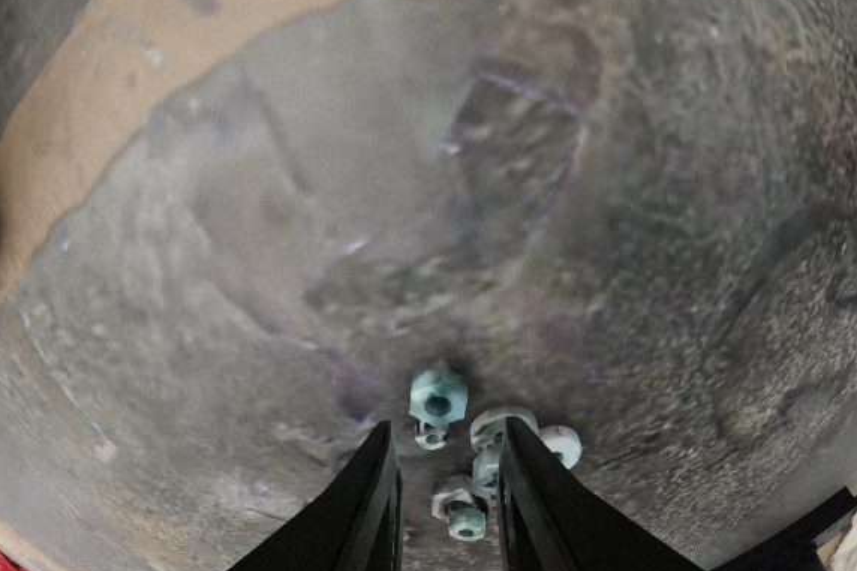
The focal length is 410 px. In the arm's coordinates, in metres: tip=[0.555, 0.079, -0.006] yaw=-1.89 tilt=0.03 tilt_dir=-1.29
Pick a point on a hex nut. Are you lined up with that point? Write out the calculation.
Hex nut: at (445, 391)
Where the gripper would land: (441, 376)
Error right in the image ~ 0.000 m
Error up in the image ~ 0.003 m
Image right, in the arm's axes = (cos(yaw), sin(yaw)) = (cos(-1.89), sin(-1.89)) = (-0.314, -0.949)
Image up, in the arm's axes = (-sin(yaw), cos(yaw)) = (0.949, -0.314)
Move = error right * image right + error up * image up = 0.000 * (-0.314, -0.949) + 0.003 * (0.949, -0.314) = (0.003, -0.001) m
Goal = tip + move = (0.555, 0.079) + (0.003, -0.001) = (0.558, 0.078) m
Distance to move = sqrt(0.003**2 + (-0.001)**2) = 0.003 m
Lined up (within 0.02 m)? 0.003 < 0.02, so yes
